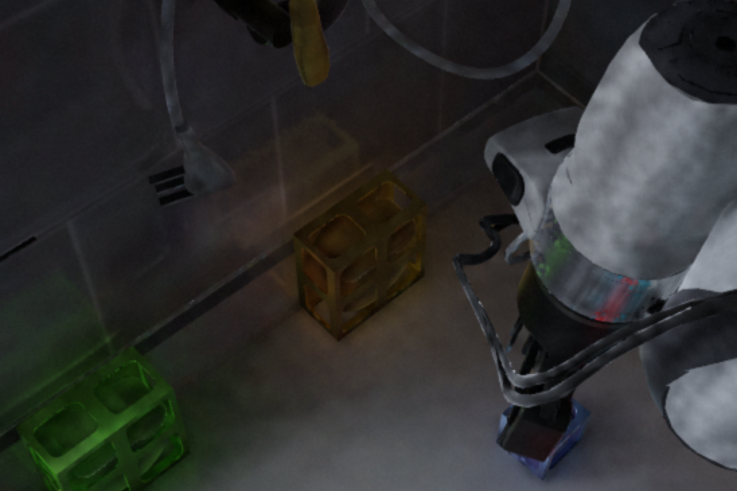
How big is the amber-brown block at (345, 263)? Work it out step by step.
Real span ≈ 12.4 cm
Edge pixels: (299, 299), (426, 203)
Span in the image = √((426 - 299)² + (299 - 203)²) = 159 px
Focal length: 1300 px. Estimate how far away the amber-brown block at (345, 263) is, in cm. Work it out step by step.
Distance = focal length · real span / span in the image = 1300 · 12.4 / 159 = 101.4 cm
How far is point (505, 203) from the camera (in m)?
1.061
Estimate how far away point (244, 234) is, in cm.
90.3
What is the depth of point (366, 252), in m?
0.916
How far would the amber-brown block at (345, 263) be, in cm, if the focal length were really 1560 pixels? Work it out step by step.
Distance = focal length · real span / span in the image = 1560 · 12.4 / 159 = 121.7 cm
